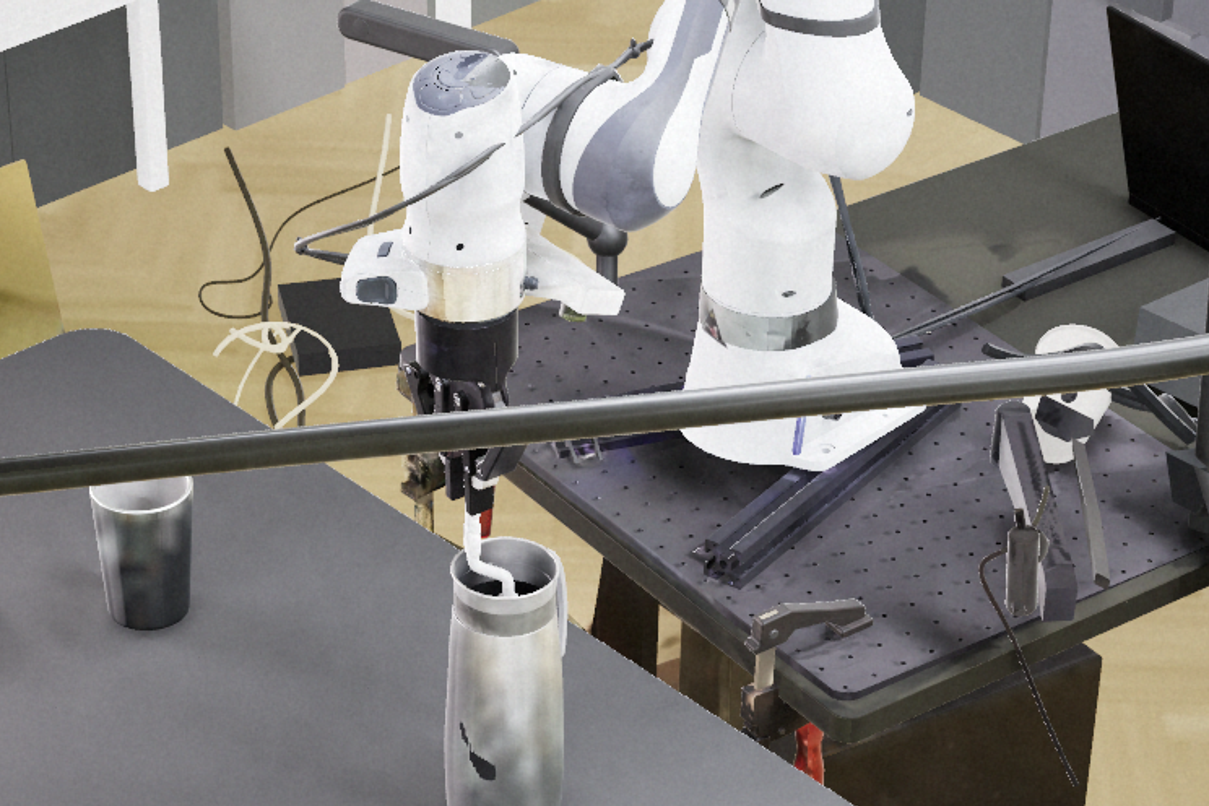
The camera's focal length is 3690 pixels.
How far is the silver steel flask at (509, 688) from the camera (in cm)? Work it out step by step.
True size ≈ 8.8 cm
Endpoints: (446, 687), (561, 690)
Size in the image = √((561 - 446)² + (690 - 687)²) = 115 px
Depth = focal length × true size / size in the image = 3690 × 8.8 / 115 = 282.4 cm
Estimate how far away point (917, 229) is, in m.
3.614
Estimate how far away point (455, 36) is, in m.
3.246
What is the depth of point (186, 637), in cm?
308.5
